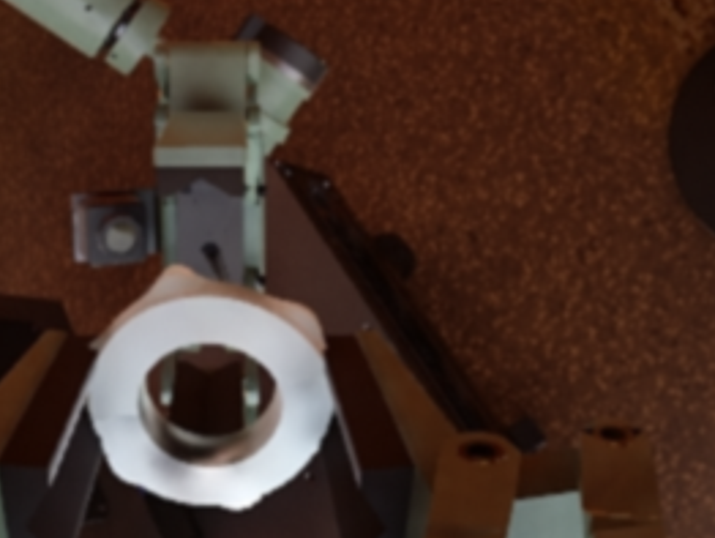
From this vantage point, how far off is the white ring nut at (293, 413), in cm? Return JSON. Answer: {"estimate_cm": 13.6}
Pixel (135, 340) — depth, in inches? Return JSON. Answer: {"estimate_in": 5.0}
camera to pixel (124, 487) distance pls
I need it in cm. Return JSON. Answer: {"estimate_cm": 58.4}
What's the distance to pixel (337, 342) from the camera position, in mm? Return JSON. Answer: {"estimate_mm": 140}
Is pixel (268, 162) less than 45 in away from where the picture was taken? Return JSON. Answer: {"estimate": true}
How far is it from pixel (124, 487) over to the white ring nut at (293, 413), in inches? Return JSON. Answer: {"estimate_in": 20.1}
